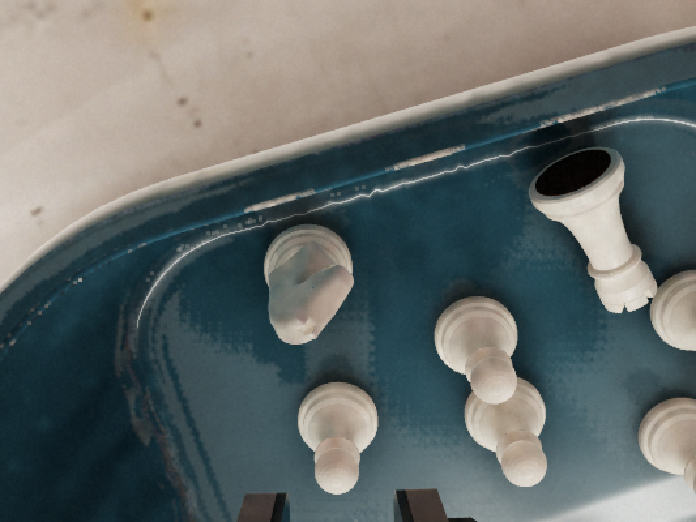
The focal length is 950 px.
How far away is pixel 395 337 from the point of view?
0.189 m

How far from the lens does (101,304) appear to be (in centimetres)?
17.6

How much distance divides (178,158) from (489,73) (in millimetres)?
61

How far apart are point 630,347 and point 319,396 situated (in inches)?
2.47

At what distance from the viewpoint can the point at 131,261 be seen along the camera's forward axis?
17.6cm

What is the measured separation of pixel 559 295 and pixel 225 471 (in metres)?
0.078

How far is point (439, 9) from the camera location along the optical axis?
17.4 centimetres

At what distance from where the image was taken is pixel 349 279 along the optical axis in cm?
15.9

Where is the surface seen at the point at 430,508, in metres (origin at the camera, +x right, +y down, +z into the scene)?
(0.012, 0.037, 0.143)

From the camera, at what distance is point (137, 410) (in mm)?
190

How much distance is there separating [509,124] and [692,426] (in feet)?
0.333

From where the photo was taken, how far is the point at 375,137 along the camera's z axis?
0.371 feet

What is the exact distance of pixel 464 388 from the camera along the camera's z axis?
0.632 ft

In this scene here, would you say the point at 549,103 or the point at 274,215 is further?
the point at 274,215

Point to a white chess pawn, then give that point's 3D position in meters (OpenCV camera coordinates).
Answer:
(334, 424), at (-0.003, 0.032, 0.183)

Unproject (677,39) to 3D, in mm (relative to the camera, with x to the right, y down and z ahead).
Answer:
(38, -26, 112)

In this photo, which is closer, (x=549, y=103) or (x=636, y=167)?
(x=549, y=103)
